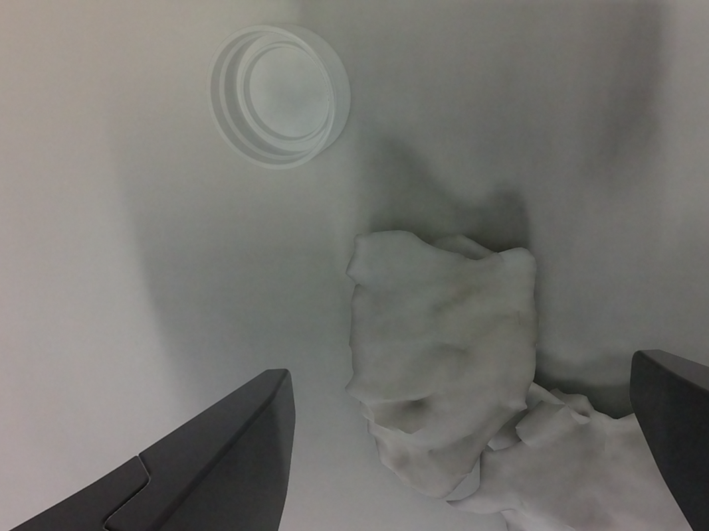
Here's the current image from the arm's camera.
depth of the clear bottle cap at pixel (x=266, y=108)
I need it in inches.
5.6 inches
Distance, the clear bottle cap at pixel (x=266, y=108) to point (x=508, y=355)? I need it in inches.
3.2 inches
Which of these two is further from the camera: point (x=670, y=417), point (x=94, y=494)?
Point (x=670, y=417)
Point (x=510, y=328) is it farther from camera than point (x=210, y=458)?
Yes
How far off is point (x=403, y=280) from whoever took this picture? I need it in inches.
5.0 inches
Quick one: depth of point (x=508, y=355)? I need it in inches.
5.4 inches
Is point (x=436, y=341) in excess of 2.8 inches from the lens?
Yes
